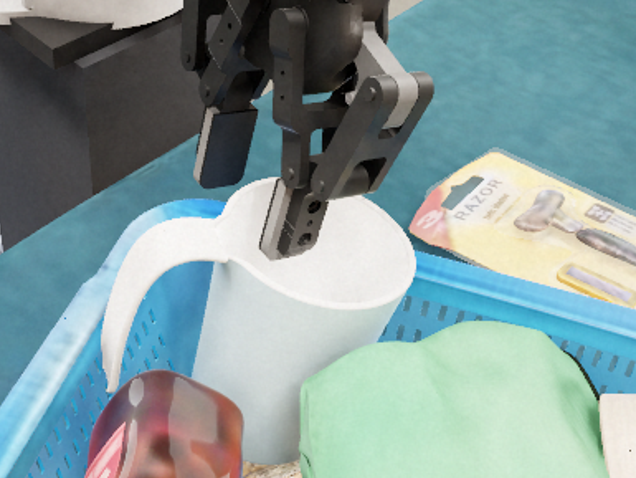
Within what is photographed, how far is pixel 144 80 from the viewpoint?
31.91 inches

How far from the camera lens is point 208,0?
47.5 cm

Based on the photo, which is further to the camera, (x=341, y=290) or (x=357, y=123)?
(x=341, y=290)

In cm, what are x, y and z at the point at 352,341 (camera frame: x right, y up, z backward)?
(1.4, -4.0, -45.0)

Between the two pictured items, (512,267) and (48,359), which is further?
(512,267)

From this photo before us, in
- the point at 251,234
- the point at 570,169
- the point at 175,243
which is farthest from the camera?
the point at 570,169

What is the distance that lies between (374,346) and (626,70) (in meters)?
0.448

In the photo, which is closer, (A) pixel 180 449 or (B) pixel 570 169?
(A) pixel 180 449

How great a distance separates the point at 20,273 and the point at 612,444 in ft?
1.102

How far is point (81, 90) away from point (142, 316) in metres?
0.309

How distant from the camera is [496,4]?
85.2 cm

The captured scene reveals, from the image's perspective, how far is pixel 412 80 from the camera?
1.310ft

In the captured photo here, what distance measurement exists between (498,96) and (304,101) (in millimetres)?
132

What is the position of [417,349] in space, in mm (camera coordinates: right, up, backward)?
(37, -41, -427)

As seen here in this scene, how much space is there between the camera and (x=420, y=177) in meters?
0.704

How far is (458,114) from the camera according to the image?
0.752 m

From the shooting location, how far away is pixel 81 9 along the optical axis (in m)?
0.764

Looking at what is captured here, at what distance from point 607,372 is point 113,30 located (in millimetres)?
431

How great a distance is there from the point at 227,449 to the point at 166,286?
0.108 m

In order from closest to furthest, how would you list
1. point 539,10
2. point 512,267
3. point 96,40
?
point 512,267, point 96,40, point 539,10

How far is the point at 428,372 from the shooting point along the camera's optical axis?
1.362 ft

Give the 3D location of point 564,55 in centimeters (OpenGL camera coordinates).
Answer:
(17.6, 13.1, -81.1)

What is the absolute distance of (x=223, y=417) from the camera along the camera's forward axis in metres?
0.455
